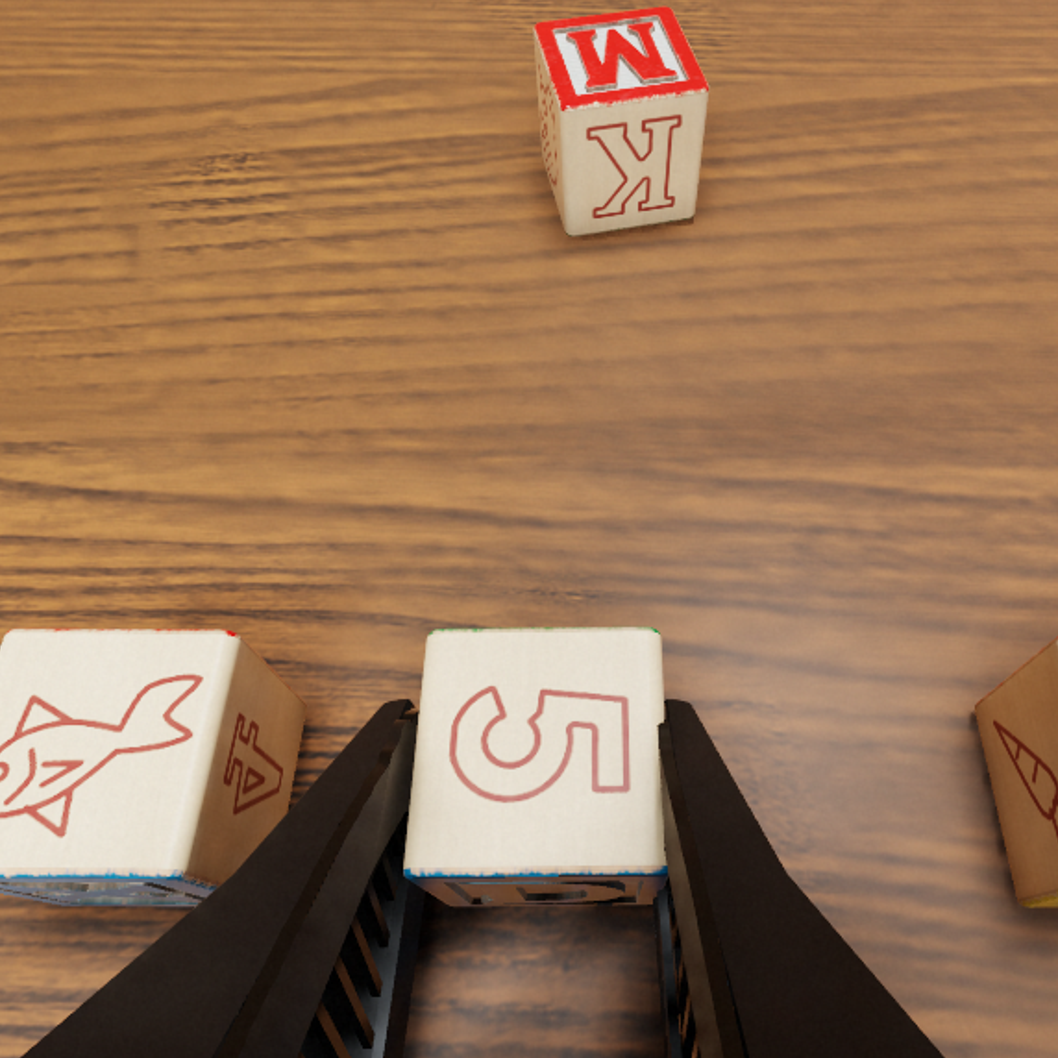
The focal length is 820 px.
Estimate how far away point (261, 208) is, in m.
0.185
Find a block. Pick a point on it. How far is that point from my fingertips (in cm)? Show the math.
Where the fingertips would meet: at (549, 734), depth ≈ 11.0 cm
Block: at (496, 722), depth ≈ 9.6 cm
Ahead = object depth - fingertip depth = 9.6 - 11.0 = -1.4 cm
Right of the fingertips ≈ -0.5 cm
Down from the fingertips ≈ -0.4 cm
Total distance = √(ahead² + right² + down²) = √((-1.4)² + (-0.5)² + (-0.4)²) = 1.5 cm
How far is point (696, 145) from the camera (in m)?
0.167
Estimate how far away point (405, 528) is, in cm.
14.6
